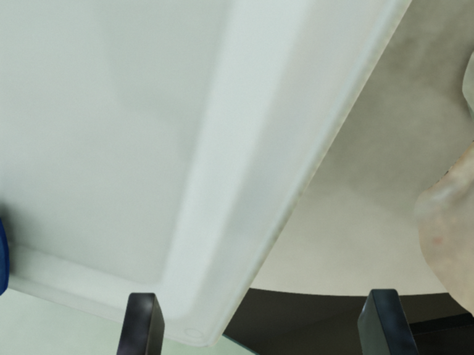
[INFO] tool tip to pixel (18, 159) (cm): 11.5
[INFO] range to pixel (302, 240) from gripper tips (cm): 28.5
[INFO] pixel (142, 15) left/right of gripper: left
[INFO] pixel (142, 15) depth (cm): 11.2
